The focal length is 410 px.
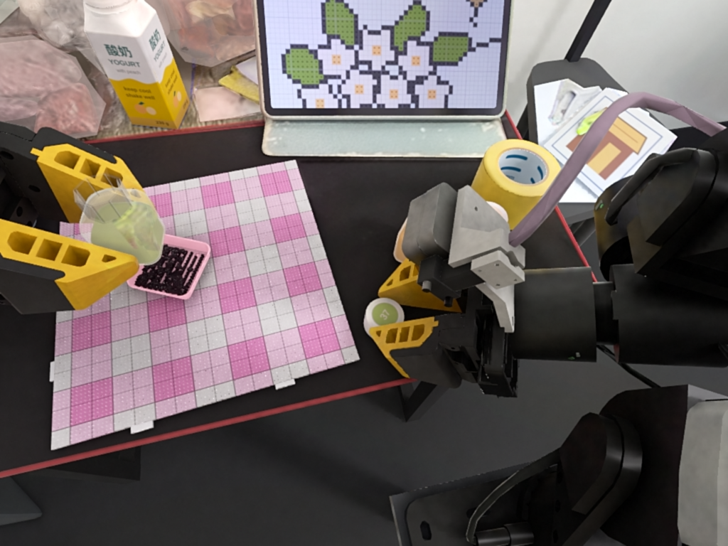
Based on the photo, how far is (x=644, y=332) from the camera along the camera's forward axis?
21.0 centimetres

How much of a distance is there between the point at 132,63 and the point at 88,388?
27.7 cm

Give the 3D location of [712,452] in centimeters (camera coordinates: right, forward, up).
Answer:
(11.3, 13.3, -5.8)

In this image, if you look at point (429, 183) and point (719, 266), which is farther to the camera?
point (429, 183)

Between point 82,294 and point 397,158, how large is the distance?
0.301 metres

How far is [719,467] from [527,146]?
298 millimetres

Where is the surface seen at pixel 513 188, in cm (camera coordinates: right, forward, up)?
(12.5, 34.3, 7.1)

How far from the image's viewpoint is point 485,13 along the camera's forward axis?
1.345 feet

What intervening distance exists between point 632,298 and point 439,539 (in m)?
0.178

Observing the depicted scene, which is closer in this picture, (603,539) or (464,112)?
(603,539)

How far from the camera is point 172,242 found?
343mm

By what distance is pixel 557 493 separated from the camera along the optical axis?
0.203 metres

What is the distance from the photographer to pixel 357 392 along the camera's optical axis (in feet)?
0.985

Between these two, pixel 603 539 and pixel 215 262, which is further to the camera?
pixel 215 262

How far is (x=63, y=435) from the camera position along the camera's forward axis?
0.894 ft

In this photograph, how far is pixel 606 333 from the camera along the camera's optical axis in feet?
0.750

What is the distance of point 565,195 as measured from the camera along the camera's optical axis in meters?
0.615
